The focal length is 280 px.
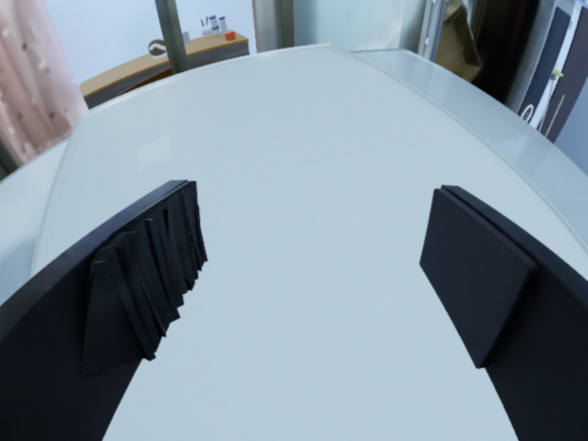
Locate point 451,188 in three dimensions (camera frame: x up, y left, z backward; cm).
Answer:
(1.0, -4.6, -7.3)

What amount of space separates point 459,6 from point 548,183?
0.56 meters

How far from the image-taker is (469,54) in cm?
54.6

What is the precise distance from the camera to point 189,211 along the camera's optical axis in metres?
0.08

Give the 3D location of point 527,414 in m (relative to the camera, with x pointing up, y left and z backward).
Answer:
(-0.034, -0.042, -0.028)

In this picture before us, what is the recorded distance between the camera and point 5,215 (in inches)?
5.78

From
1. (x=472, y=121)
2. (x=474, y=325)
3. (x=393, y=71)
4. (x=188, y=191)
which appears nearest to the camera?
(x=474, y=325)

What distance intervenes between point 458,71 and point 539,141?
1.744 feet

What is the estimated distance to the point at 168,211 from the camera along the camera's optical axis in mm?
62

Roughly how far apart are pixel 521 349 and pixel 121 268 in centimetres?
7.6

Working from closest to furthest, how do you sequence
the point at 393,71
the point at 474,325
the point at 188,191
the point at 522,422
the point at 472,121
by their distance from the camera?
the point at 522,422
the point at 474,325
the point at 188,191
the point at 472,121
the point at 393,71

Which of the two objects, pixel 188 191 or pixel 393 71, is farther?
pixel 393 71

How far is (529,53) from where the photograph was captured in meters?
0.45

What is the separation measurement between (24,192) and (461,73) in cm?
85.7

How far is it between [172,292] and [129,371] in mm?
23

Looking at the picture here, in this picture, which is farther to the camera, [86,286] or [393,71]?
[393,71]

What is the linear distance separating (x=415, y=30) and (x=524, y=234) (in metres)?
0.35

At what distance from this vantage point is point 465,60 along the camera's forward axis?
549 mm

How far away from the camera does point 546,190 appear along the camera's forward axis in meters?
0.14

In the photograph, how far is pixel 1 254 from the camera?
0.12 meters

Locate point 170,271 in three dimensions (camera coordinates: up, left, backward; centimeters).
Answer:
(-1.2, 3.1, -6.4)

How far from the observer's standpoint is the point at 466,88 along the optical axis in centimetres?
23.1
